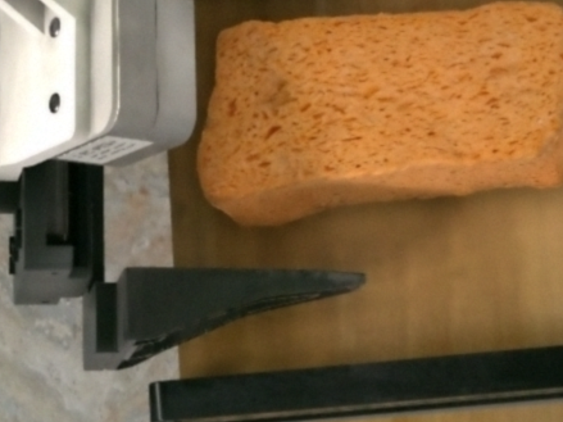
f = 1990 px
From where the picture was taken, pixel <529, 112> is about 22.6 in away.
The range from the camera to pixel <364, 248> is 23.9 in.
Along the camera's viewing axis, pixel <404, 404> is 23.5 in out.
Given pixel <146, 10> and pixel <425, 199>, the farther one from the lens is pixel <425, 199>.
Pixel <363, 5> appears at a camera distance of 24.5 in.
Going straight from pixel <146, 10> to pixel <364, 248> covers 5.6 in.
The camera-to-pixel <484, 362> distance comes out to 22.4 in.
